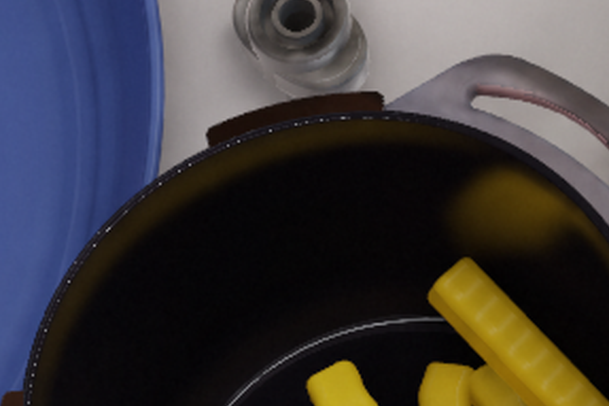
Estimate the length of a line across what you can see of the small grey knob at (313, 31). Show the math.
Real span ≈ 2.4 cm
Endpoints: (240, 46), (358, 23)
Span in the image = √((358 − 240)² + (46 − 23)²) = 120 px
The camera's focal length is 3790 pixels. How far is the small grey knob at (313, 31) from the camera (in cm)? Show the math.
Depth = focal length × real span / span in the image = 3790 × 2.4 / 120 = 75.8 cm
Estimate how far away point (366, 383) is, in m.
0.731
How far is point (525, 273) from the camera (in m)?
0.715
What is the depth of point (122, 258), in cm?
67.3
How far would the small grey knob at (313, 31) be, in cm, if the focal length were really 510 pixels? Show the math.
Depth = focal length × real span / span in the image = 510 × 2.4 / 120 = 10.2 cm
